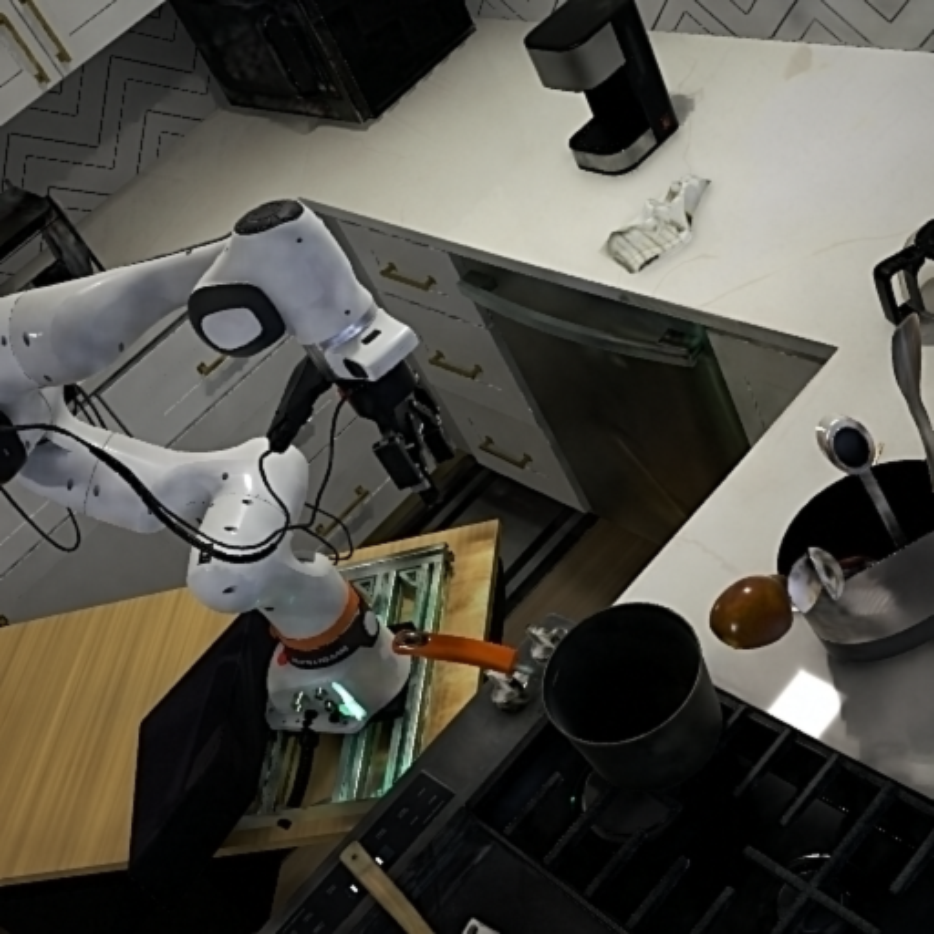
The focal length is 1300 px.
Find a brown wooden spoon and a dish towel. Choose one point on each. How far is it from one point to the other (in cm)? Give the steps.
Brown wooden spoon: at (752, 601), depth ≈ 118.6 cm
Dish towel: at (661, 219), depth ≈ 203.4 cm
Gap in the image plane ≈ 51.0 cm
Depth gap = 203.4 - 118.6 = 84.8 cm
Distance = sqrt(gap in the image plane^2 + depth gap^2) = sqrt(51.0^2 + 84.8^2) = 99.0 cm
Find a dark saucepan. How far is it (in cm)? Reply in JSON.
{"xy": [626, 712], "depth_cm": 140.2}
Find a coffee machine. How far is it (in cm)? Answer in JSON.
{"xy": [571, 33], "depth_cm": 208.3}
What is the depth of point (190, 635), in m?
2.162
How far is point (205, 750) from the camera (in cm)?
173.8
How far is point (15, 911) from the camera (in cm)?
202.8
